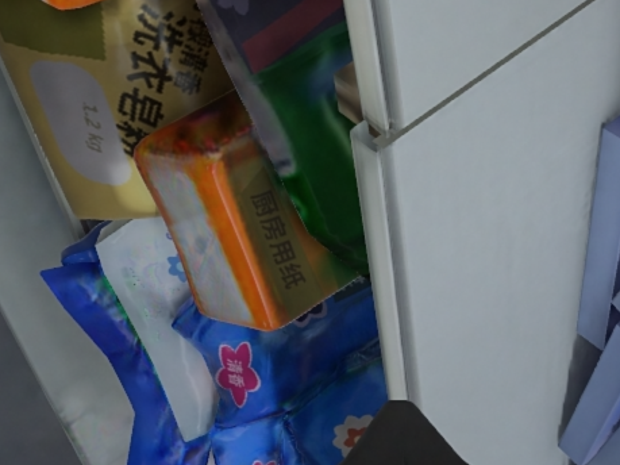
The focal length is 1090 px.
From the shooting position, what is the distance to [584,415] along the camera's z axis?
59.5 cm

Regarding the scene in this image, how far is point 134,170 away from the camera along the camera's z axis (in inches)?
32.91

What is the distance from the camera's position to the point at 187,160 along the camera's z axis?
741mm

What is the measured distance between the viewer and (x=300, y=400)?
105.0 cm

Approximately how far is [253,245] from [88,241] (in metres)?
0.282

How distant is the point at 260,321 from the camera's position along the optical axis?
79.4cm

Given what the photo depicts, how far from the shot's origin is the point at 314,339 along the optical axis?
40.05 inches

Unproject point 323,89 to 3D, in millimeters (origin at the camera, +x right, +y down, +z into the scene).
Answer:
(9, -97, 745)

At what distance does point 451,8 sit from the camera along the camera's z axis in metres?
0.358

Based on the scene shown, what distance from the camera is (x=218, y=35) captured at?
0.703m

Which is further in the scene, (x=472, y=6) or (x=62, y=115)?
(x=62, y=115)

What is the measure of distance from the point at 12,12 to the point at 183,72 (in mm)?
121

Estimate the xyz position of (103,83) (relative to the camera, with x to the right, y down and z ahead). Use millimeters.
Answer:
(-147, -106, 784)

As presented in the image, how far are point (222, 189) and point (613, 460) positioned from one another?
1.003ft

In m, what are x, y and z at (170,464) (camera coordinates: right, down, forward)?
(-0.138, 0.231, 1.118)

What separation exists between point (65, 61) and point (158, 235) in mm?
221

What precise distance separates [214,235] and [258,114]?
0.096 metres

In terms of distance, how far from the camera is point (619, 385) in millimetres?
550

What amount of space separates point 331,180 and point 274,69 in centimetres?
8.9
